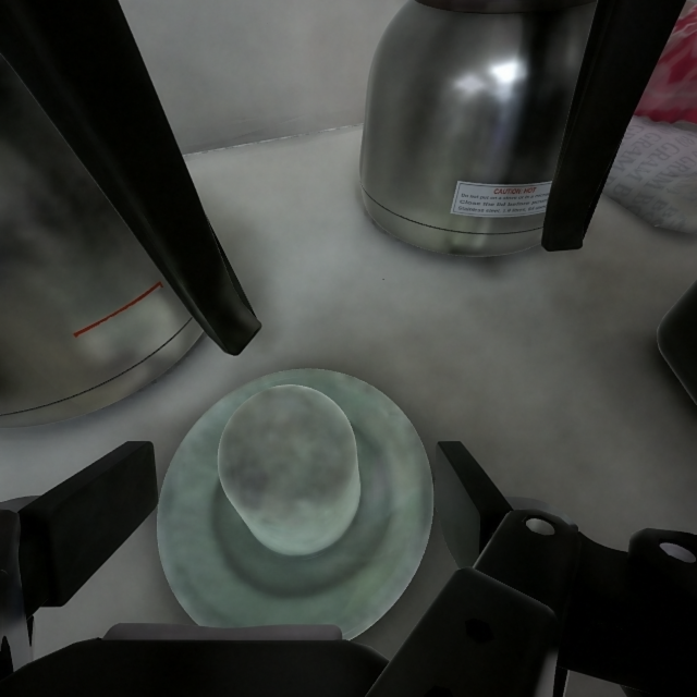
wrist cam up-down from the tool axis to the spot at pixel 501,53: 0.169 meters up
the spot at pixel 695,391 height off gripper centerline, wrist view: 0.010 meters up
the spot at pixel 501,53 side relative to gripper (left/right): right
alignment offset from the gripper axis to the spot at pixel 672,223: 0.260 meters right / 0.109 meters up
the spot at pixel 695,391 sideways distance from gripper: 0.178 meters right
